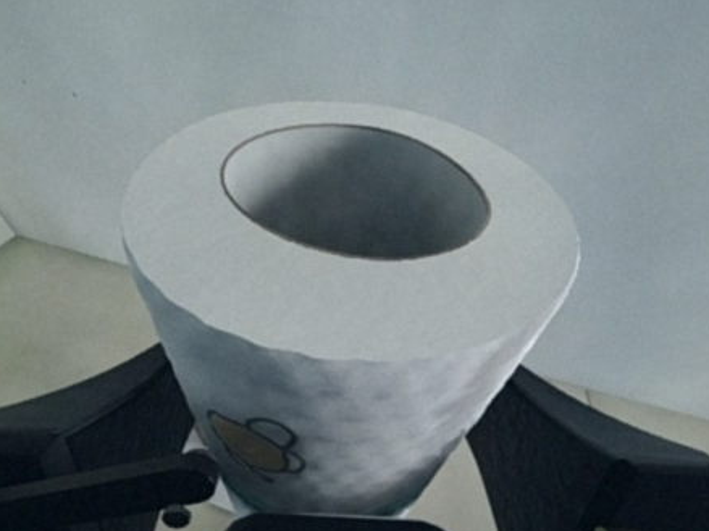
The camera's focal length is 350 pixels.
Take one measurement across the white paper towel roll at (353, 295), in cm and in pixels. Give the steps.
Physical size ~ 7.3 cm
Edges: (175, 374), (565, 203)
Size in the image = sqrt((565 - 175)**2 + (374 - 203)**2) = 426 px
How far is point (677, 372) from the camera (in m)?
0.605
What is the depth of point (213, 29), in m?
0.427
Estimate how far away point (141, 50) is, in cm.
47.0
